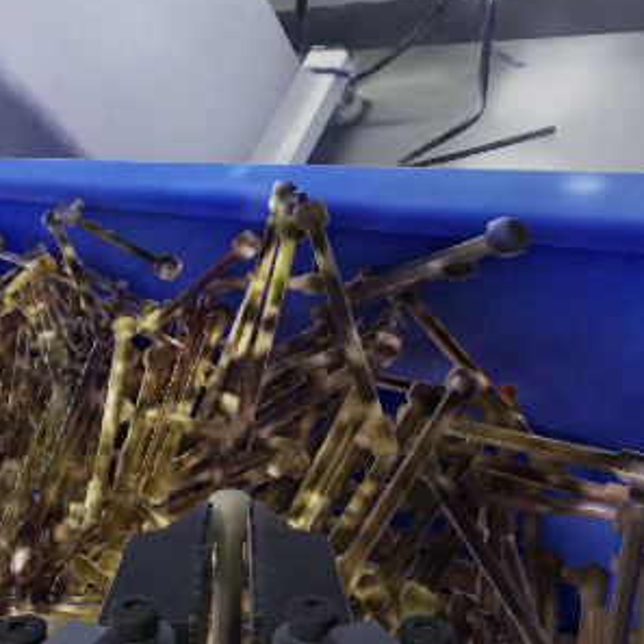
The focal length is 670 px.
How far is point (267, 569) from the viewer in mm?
108

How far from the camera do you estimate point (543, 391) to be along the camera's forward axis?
291 mm

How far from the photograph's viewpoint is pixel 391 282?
236mm

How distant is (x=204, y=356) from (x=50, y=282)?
0.415 feet

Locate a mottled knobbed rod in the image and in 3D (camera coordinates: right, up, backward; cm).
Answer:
(220, 397), at (-3.5, -2.3, -22.8)

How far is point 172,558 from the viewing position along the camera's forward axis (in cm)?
11.0

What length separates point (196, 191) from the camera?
0.28 m

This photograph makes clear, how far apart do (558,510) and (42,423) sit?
8.54 inches

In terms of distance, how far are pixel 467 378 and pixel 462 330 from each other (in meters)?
0.04

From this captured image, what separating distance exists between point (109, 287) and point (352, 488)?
156 mm

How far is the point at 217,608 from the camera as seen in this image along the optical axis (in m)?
0.14

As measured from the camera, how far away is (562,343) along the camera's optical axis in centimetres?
25.4

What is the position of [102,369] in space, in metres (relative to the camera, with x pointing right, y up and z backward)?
(-0.107, -0.021, -0.319)

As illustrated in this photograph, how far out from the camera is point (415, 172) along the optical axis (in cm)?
23.8

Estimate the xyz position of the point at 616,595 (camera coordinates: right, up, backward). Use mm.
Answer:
(79, -72, -211)
